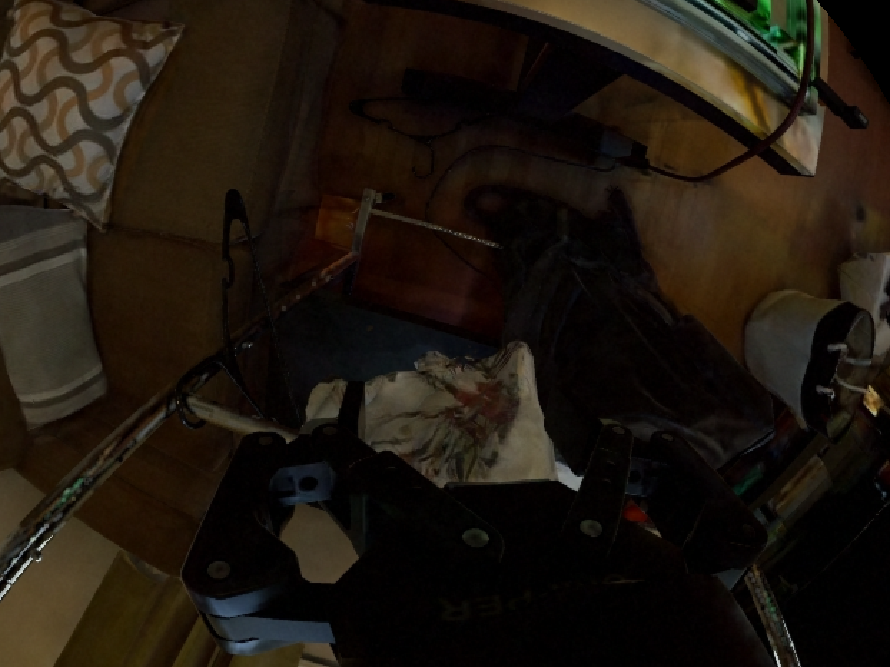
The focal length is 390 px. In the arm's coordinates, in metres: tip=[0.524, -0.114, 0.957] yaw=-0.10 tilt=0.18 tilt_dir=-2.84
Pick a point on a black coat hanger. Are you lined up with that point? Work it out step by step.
Black coat hanger: pixel (231, 367)
Where the gripper would land: (457, 220)
Offset right in the image ~ -0.245 m
Offset up in the image ~ -0.105 m
Image right, in the arm's axes = (cos(yaw), sin(yaw)) = (cos(-0.10), sin(-0.10)) = (0.995, -0.100)
Image up, in the arm's axes = (-sin(yaw), cos(yaw)) = (0.100, 0.995)
Move = offset right * image right + offset up * image up = -0.245 * (0.995, -0.100) + (-0.105) * (0.100, 0.995) = (-0.254, -0.080) m
Target = tip + move = (0.524, -0.114) + (-0.254, -0.080) = (0.270, -0.194) m
Length of the move = sqrt((-0.254)**2 + (-0.080)**2) = 0.266 m
Lined up (within 0.02 m)? 0.266 >= 0.02, so no
